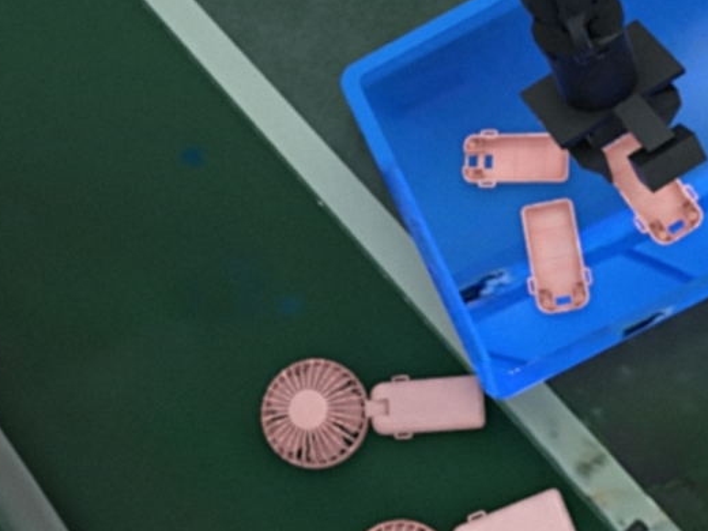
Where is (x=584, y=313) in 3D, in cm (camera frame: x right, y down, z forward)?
(18.9, 3.9, 82.2)

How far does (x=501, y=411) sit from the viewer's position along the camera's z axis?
0.840 metres

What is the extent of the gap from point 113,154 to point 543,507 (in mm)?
523

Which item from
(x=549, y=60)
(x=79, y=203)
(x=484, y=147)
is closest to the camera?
(x=549, y=60)

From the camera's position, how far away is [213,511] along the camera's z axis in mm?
889

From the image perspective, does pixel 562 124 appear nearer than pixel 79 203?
Yes

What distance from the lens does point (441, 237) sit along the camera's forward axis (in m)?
0.870

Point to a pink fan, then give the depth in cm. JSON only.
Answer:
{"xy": [414, 403], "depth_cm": 83.9}

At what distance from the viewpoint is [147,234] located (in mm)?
968

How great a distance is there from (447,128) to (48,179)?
40.0cm

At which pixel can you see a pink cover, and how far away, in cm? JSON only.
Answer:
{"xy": [516, 154], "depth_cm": 86.7}

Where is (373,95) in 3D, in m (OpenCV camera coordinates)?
(0.019, -0.154, 0.918)

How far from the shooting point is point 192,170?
3.183ft

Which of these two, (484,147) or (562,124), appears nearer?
(562,124)

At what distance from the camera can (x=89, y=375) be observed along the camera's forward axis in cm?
95.1

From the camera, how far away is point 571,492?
81.0cm

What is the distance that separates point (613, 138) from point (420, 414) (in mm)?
276

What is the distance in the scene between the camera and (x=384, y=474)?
85.5cm
